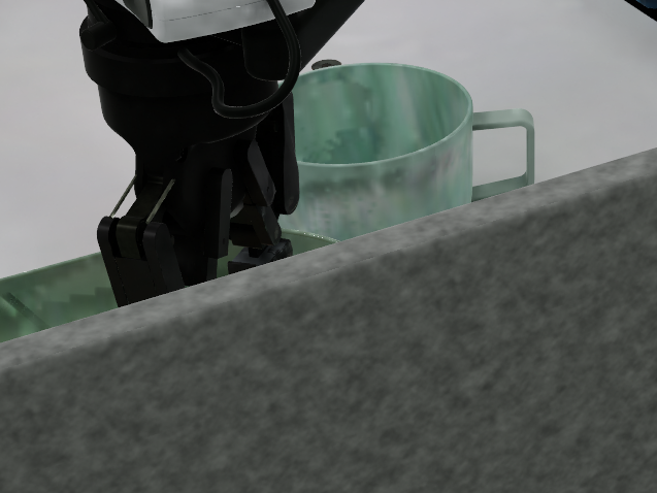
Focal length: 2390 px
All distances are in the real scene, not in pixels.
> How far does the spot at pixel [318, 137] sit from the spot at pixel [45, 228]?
166 mm.
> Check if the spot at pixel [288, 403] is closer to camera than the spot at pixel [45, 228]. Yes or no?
Yes.
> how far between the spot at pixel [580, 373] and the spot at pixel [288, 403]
93 mm.
